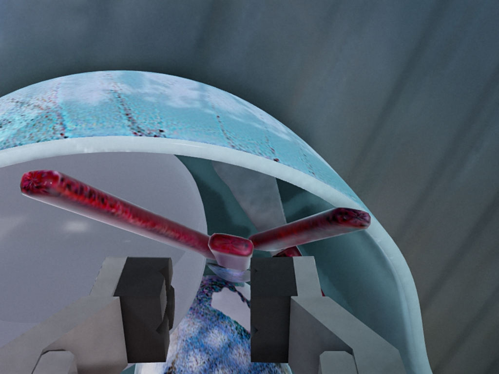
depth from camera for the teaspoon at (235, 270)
22.8 cm.
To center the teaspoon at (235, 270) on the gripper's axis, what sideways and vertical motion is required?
0.3 cm right and 5.5 cm down.
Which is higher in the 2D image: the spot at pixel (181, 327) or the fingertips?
The fingertips.
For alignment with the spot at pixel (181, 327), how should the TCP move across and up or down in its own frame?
2.0 cm left and 7.9 cm down.
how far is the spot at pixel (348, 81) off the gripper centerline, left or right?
5.1 cm right.
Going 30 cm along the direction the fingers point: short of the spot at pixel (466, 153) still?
No.
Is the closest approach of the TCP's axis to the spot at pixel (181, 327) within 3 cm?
No.
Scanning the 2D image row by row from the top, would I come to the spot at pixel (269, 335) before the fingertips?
No.
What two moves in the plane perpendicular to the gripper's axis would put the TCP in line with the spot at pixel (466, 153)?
11.5 cm right and 2.5 cm down.
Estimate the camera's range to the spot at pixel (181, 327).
23.2 cm.
